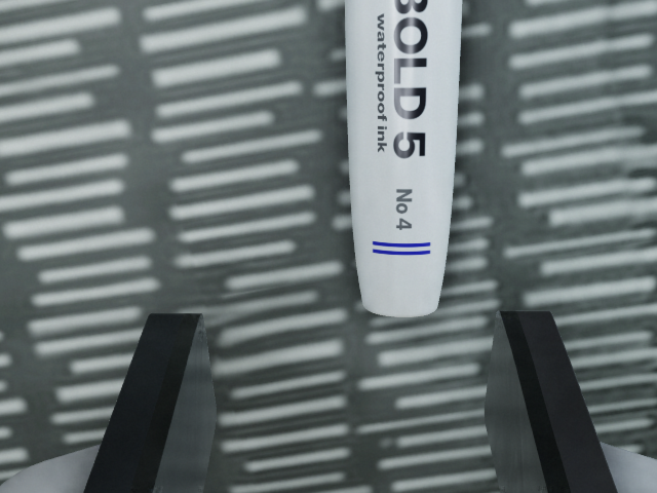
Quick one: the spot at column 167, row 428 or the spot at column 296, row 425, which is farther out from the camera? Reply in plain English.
From the camera's viewpoint, the farther of the spot at column 296, row 425 and the spot at column 167, row 428 is the spot at column 296, row 425.

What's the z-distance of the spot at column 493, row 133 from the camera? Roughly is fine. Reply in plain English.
Measured from the camera, the spot at column 493, row 133 is 0.14 meters away.

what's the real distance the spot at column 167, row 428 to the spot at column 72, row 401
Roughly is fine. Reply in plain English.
The distance from the spot at column 167, row 428 to the spot at column 72, row 401 is 0.09 meters.

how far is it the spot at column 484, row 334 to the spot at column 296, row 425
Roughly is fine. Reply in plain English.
The 3D distance between the spot at column 484, row 334 and the spot at column 296, row 425 comes to 0.05 meters.

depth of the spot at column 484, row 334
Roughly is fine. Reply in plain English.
The depth of the spot at column 484, row 334 is 0.15 meters.

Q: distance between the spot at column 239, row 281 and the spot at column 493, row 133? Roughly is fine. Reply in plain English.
The estimated distance from the spot at column 493, row 133 to the spot at column 239, row 281 is 0.06 meters.

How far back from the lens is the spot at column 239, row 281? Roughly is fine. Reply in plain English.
The distance between the lens and the spot at column 239, row 281 is 0.15 meters.

